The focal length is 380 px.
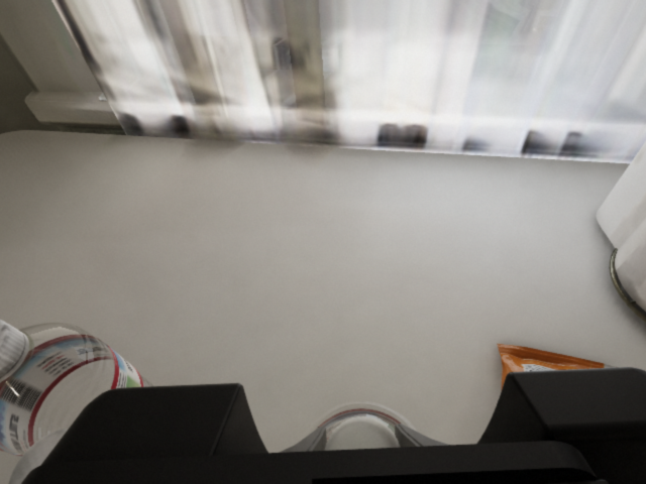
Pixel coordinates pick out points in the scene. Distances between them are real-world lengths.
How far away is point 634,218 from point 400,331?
26.7cm

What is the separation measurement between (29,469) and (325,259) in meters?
0.32

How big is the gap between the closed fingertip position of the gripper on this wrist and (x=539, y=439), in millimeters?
121

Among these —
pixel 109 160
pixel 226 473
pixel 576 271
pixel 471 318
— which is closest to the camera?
pixel 226 473

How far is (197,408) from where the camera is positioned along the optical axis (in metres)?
0.05

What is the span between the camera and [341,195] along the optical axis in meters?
0.50

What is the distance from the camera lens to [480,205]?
1.546 feet

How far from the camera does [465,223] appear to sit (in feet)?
1.49

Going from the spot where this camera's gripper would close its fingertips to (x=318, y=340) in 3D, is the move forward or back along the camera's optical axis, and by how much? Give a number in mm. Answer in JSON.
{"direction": "forward", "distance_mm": 223}

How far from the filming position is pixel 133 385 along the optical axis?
9.51 inches

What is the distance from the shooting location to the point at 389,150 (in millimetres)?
550

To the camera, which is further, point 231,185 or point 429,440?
point 231,185

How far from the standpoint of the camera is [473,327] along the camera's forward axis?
14.55 inches

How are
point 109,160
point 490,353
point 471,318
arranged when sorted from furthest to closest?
point 109,160, point 471,318, point 490,353

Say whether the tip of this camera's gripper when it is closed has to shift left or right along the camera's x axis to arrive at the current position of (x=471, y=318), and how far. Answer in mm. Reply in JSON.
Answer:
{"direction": "right", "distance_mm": 137}

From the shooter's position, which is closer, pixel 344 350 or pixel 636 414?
pixel 636 414

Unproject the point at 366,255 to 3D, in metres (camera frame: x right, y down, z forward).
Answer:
(0.051, 0.015, 0.434)

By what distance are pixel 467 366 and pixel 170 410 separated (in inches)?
13.70

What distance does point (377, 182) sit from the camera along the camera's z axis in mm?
510

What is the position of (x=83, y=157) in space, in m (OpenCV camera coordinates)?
(-0.347, -0.123, 0.581)

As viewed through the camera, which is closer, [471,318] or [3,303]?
[471,318]

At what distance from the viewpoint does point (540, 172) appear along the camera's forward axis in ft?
1.65

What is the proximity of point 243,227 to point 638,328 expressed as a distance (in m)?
0.43

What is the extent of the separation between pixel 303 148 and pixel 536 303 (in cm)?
36.9

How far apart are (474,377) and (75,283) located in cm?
42.7

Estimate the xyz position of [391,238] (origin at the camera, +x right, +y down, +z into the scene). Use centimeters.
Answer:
(8.2, -0.5, 44.7)

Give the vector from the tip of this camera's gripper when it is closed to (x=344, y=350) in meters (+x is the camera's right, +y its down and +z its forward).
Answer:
(0.008, 0.027, 0.215)
